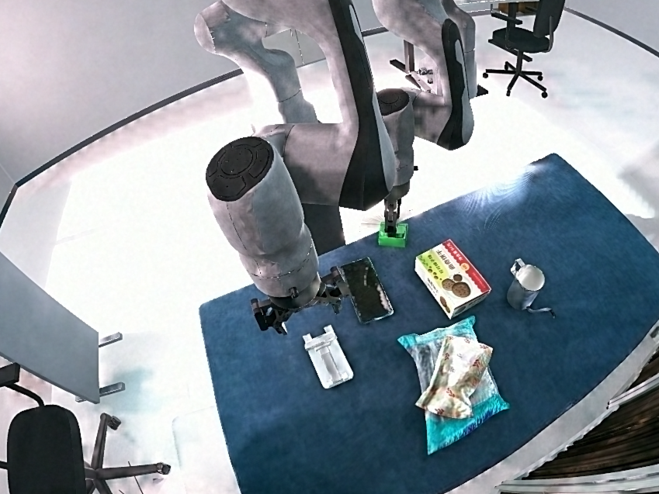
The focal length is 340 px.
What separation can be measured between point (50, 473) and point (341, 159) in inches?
56.39

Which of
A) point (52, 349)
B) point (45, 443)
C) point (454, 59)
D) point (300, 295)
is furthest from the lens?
point (52, 349)

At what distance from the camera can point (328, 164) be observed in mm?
343

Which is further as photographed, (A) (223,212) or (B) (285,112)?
(B) (285,112)

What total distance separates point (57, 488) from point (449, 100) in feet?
5.331

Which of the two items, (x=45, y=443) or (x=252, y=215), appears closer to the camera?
(x=252, y=215)

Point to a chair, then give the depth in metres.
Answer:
(44, 432), 0.857 metres

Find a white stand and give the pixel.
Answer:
[331, 372]

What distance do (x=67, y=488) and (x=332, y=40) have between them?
144.5 centimetres

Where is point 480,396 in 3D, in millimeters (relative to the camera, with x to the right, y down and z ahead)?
(272, 269, 536)

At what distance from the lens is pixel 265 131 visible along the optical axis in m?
0.362

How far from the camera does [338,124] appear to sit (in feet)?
1.169

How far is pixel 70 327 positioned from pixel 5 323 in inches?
18.24

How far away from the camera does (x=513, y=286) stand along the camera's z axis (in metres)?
0.657

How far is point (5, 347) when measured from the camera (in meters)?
0.883

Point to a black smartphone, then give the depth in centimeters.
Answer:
[362, 275], 79.0 centimeters

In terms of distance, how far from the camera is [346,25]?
0.269m

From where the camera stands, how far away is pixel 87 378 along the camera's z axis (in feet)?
4.455

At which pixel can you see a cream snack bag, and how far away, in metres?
(452, 395), 0.521 metres

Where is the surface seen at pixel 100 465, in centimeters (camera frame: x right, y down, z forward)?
(-100.9, 102.0, 109.0)

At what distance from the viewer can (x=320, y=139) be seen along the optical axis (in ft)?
1.136

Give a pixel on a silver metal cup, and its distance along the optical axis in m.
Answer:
(530, 274), 0.662 m
